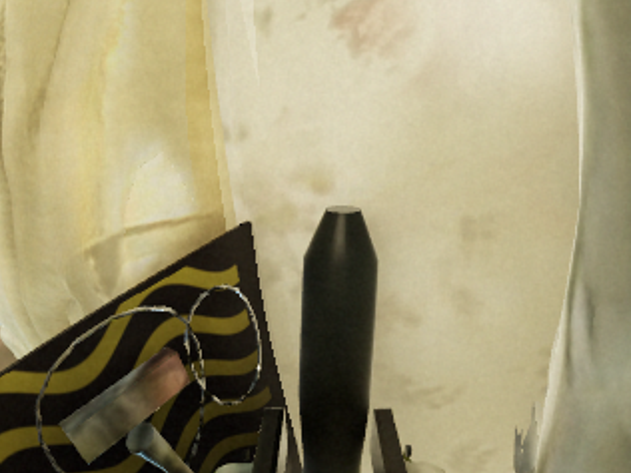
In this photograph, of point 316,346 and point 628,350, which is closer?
point 628,350

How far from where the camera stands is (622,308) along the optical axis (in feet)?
0.162

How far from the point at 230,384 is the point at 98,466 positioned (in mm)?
55

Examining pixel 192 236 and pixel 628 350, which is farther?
pixel 192 236

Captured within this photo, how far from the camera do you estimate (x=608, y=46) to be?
4.2 cm

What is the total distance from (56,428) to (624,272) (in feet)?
0.402

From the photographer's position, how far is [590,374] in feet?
0.187

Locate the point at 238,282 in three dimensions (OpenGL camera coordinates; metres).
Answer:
(-0.026, -0.016, -0.137)

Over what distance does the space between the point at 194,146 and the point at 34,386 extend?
8.9cm

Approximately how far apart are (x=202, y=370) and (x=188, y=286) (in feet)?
0.089

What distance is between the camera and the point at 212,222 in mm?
139

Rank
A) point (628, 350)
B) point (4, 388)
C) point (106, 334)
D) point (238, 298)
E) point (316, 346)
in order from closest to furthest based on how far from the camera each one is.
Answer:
point (628, 350) → point (4, 388) → point (106, 334) → point (316, 346) → point (238, 298)

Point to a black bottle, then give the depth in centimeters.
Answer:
(328, 438), 12.6 centimeters

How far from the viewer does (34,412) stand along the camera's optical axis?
76mm

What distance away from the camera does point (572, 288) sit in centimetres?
6.1

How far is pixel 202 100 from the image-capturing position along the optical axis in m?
0.132

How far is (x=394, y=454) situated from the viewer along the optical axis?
0.112 meters

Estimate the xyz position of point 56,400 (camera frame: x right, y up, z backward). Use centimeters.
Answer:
(-6.4, -4.3, -8.2)
